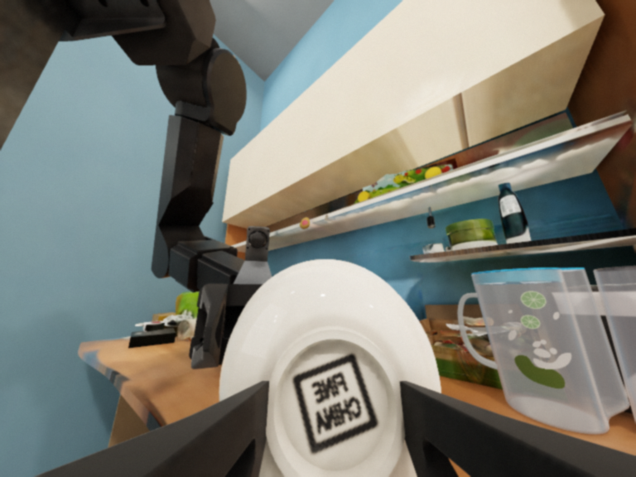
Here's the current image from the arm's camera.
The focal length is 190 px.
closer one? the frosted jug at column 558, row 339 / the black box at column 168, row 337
the frosted jug

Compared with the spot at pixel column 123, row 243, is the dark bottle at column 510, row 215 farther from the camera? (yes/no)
no

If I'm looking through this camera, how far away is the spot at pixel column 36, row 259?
74.8 cm

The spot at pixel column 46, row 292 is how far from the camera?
75.1 cm

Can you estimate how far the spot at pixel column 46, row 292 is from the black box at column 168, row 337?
52.0 cm

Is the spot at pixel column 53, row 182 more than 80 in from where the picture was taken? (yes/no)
no

